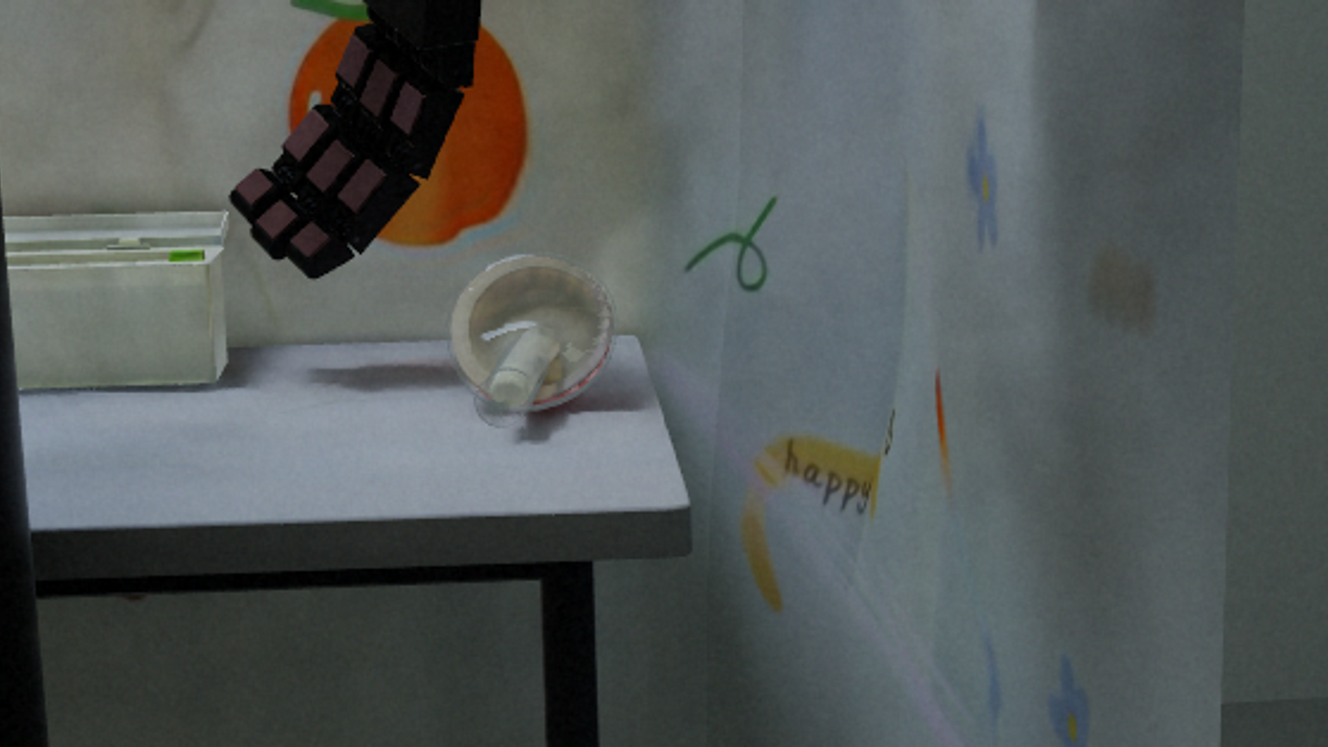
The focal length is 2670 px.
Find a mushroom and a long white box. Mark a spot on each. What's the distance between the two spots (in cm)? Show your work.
Mushroom: pixel (512, 322), depth: about 154.2 cm
Long white box: pixel (136, 310), depth: about 162.7 cm
Offset in the image plane: about 23.6 cm
Depth offset = 162.7 - 154.2 = 8.5 cm
Straight-line distance = sqrt(offset in the image plane^2 + depth offset^2) = sqrt(23.6^2 + 8.5^2) = 25.1 cm
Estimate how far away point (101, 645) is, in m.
1.855
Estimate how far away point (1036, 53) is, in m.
1.346
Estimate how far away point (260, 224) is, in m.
1.631
